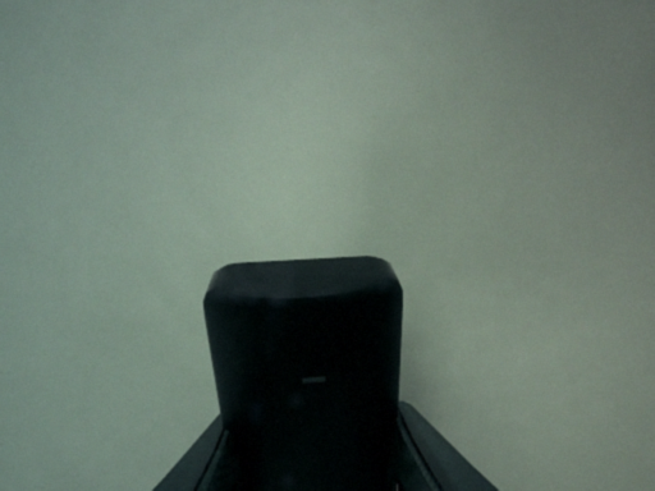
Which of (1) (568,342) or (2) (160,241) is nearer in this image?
(2) (160,241)

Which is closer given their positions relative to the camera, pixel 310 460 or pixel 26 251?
pixel 310 460

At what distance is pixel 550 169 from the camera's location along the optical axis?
172 mm

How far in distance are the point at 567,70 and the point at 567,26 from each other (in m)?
0.017

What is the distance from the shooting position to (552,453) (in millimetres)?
191

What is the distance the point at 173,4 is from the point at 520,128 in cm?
13.8

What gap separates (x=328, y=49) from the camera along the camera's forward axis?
0.154 m

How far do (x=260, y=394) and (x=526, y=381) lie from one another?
152 millimetres

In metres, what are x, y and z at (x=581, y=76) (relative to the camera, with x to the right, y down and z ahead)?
(0.102, -0.068, 0.168)

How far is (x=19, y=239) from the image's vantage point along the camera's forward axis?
0.150 meters

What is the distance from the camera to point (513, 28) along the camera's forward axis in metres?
0.162

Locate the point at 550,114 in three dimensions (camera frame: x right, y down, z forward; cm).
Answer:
(9.0, -5.3, 16.8)

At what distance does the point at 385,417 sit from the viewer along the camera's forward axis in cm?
8.1

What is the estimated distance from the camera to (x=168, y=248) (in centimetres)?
15.7

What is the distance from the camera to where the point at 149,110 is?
0.490ft

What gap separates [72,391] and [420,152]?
16.3 cm

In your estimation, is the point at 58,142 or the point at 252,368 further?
the point at 58,142
